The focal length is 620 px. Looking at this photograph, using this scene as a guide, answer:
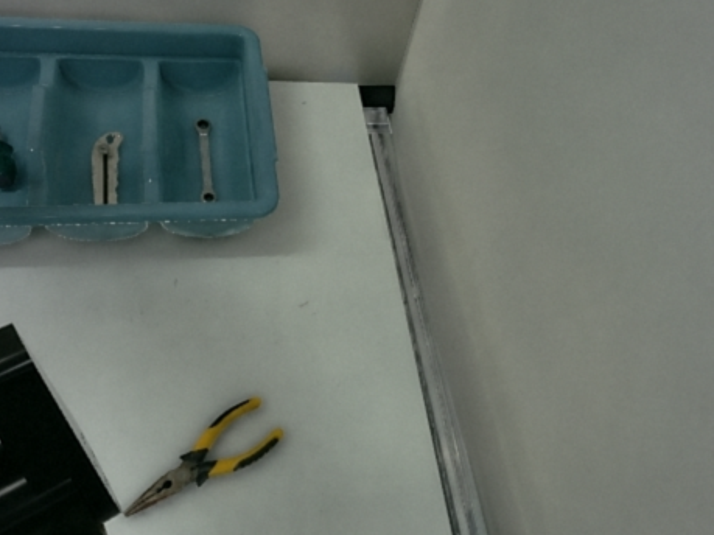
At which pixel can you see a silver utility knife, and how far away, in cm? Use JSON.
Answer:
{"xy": [105, 156], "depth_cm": 78.4}

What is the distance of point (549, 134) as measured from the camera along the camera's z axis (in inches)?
19.87

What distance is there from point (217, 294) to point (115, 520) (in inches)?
10.22

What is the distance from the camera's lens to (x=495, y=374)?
24.10 inches

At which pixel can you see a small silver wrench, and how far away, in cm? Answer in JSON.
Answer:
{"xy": [206, 134], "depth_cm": 82.6}

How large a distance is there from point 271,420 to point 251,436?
1.05 inches

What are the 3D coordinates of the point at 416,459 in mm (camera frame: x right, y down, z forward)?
(64, 208, 662)

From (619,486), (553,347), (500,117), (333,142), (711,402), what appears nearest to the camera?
(711,402)

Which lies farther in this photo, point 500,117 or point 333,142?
point 333,142

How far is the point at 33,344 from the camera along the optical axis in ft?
2.153

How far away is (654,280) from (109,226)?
56.0cm

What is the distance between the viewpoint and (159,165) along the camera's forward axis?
0.730m

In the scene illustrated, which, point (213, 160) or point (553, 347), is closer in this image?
point (553, 347)

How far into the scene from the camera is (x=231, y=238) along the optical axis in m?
0.765

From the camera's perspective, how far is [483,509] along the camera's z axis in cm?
66.4

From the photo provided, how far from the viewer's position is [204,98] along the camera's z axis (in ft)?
2.854

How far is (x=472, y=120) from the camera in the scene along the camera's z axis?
2.073ft

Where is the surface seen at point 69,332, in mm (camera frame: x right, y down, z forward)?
(-311, 70, 670)

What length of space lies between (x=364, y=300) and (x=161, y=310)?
23.7cm
